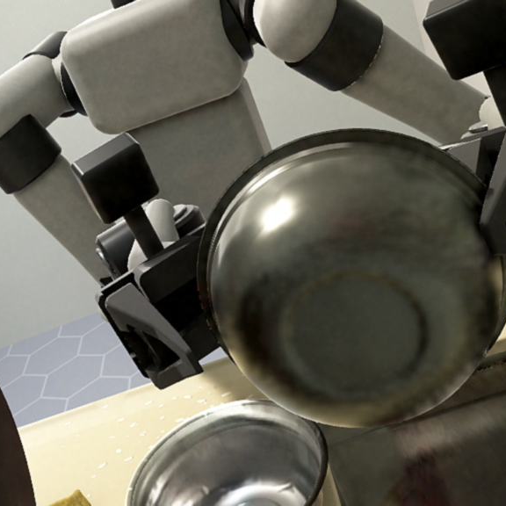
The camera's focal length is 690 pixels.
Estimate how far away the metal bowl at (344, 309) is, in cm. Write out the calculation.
Physical size: about 13.9 cm
Edge pixels: (249, 381), (465, 165)
Size in the image = sqrt((465 - 249)^2 + (381 - 165)^2) = 305 px
Depth = focal length * physical size / size in the image = 690 * 13.9 / 305 = 31.4 cm
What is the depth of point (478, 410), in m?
0.58
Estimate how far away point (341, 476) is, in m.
0.61
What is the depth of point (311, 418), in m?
0.32
